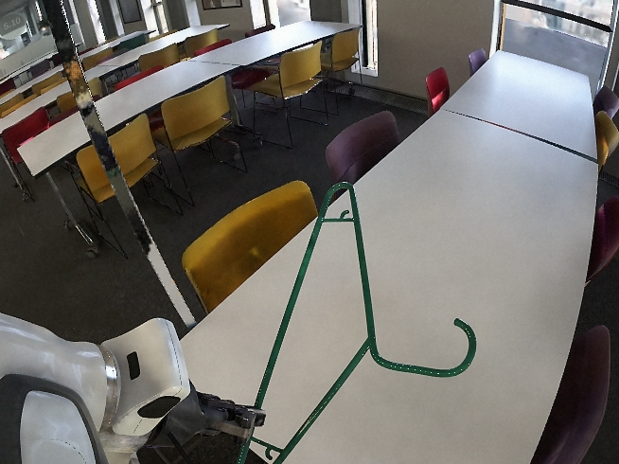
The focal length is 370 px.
> what's the real distance the green hanger @ (469, 331) to the clothes rack @ (67, 53)
Report lengths in meters.
approx. 0.592 meters
> what's the real distance the surface at (183, 367) to the surface at (98, 450)
Report lengths in meters.
approx. 0.088 meters
> what's the real distance the surface at (389, 329) to the surface at (224, 290)
Report lengths in meters.
approx. 0.558 meters
